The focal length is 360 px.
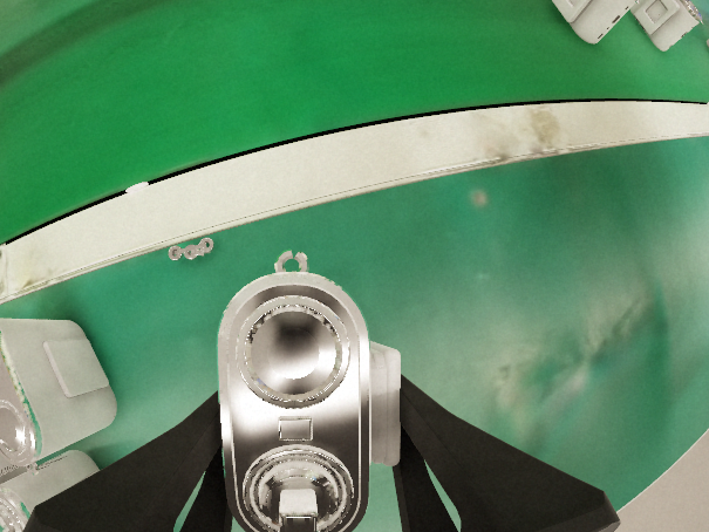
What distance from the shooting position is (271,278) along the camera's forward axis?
8.1cm

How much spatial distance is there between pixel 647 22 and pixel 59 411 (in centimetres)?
63.7

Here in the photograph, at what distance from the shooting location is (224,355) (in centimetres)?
7.7

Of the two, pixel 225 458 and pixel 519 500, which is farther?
pixel 225 458

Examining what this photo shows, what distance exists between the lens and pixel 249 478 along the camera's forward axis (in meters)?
0.073

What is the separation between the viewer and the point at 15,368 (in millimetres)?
105

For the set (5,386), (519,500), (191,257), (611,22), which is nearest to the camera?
(519,500)

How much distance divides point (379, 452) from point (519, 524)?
0.057m

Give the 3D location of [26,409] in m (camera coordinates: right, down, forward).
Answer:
(-0.138, 0.061, 0.099)

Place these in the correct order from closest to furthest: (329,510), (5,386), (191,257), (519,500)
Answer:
(519,500)
(329,510)
(5,386)
(191,257)

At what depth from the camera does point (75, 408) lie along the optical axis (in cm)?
13.3

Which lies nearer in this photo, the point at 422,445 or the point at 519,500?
the point at 519,500

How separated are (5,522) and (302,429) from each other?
0.577ft

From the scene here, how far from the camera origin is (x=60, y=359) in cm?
13.7

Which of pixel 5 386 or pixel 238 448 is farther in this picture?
pixel 5 386

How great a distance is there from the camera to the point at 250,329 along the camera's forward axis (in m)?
0.078

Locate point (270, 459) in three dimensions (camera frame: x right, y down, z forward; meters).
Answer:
(-0.019, 0.045, 0.074)

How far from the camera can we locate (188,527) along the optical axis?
7.2cm

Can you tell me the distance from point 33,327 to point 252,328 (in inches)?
5.96

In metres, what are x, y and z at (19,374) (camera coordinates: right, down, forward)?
(-0.147, 0.048, 0.105)

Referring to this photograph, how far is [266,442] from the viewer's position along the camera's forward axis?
0.076 m

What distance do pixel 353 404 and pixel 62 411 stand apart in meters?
0.148
